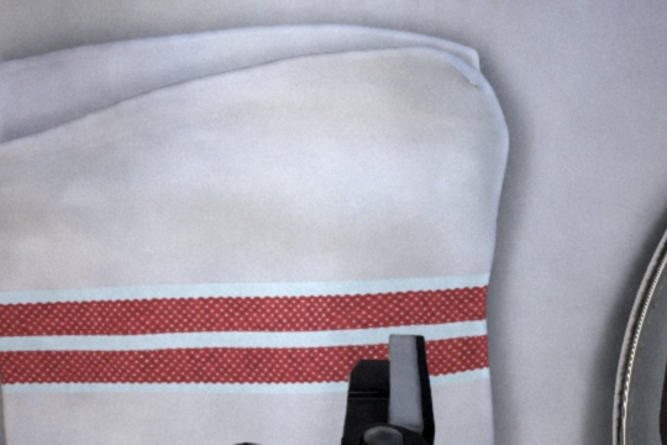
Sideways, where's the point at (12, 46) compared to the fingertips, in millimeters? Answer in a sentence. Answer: For the fingers to line up with the point at (12, 46), the hand should shift 139 millimeters to the left.
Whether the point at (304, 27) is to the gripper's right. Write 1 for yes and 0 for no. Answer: 0
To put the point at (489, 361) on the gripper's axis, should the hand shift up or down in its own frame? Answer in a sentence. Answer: In gripper coordinates, the vertical direction toward the point at (489, 361) is down.
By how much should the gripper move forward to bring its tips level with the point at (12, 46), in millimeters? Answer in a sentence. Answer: Looking down the gripper's axis, the fingertips are behind the point at (12, 46) by 105 millimeters.
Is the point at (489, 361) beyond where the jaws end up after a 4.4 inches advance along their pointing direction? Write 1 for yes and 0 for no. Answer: 0
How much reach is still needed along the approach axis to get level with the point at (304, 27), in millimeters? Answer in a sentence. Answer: Projected onto the approach axis, the distance from the fingertips to the point at (304, 27) comes to 98 millimeters.
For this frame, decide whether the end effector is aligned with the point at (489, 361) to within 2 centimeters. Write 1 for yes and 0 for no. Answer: 0
